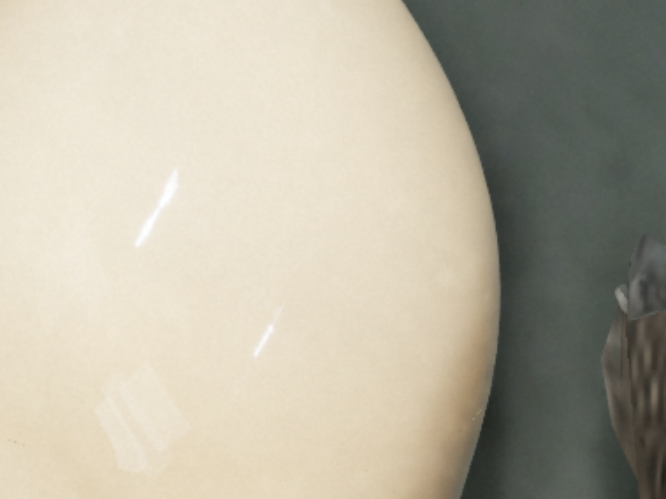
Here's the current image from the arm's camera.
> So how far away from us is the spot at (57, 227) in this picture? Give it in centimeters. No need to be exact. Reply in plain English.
Looks like 12 cm.
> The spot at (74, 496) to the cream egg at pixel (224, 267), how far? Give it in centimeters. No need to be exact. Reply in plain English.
Around 2 cm.
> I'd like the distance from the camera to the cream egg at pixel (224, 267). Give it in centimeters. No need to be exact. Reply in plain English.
The cream egg at pixel (224, 267) sits about 12 cm away.
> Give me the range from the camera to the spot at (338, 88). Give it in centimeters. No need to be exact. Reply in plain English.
Maybe 13 cm.
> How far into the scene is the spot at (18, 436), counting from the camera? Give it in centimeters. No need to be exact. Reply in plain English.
13 cm.
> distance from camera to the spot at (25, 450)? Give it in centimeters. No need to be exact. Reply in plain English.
Maybe 13 cm.
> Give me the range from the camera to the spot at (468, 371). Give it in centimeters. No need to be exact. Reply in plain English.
13 cm or so.
